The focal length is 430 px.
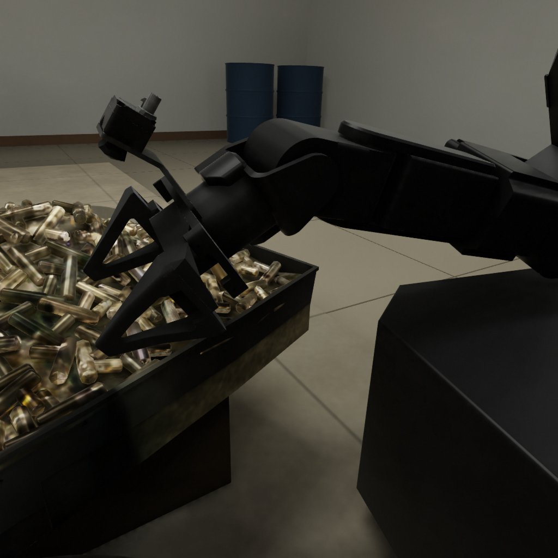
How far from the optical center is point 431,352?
0.34 meters

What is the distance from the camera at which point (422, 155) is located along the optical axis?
346 mm

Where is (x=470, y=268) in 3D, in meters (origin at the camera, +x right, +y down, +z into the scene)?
(0.525, -0.029, 1.189)

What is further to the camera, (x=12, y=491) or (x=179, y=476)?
(x=179, y=476)

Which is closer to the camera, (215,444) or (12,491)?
(12,491)

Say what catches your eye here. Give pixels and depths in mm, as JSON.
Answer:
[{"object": "black bin", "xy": [136, 404], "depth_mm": 324}]

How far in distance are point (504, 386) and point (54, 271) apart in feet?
1.23

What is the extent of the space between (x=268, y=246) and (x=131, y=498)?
3.067 feet

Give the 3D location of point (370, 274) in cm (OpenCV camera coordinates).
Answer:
(23.8, -1.1, 113.0)

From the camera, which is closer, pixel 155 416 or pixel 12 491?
pixel 12 491

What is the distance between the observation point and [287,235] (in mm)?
323

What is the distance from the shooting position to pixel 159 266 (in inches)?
10.07

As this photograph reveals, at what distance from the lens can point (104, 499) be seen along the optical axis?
16.99 inches

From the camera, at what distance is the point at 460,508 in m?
0.31

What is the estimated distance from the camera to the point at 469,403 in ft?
0.94

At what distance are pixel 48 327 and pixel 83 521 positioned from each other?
212mm

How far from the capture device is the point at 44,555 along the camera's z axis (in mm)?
416

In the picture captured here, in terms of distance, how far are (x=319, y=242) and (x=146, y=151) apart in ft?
3.59
